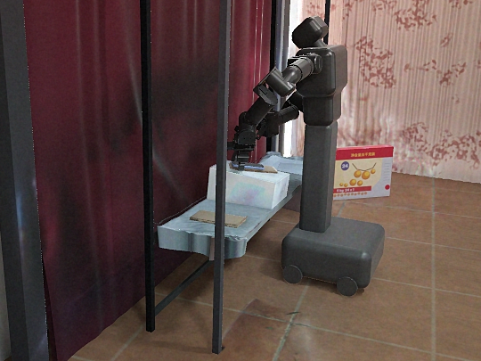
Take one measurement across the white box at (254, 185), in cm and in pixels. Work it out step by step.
Real size ≈ 17.2 cm
Edge pixels: (251, 205), (257, 172)
Size in pixels = √((257 − 251)² + (205 − 172)²) = 34 px
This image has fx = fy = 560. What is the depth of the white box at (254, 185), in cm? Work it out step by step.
Depth = focal length × real size ÷ size in pixels = 560 × 17.2 ÷ 34 = 283.3 cm
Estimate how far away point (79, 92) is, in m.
2.124
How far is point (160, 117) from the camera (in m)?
2.714
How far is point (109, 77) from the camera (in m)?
2.286
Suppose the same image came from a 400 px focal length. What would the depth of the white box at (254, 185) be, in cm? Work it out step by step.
Depth = focal length × real size ÷ size in pixels = 400 × 17.2 ÷ 34 = 202.4 cm
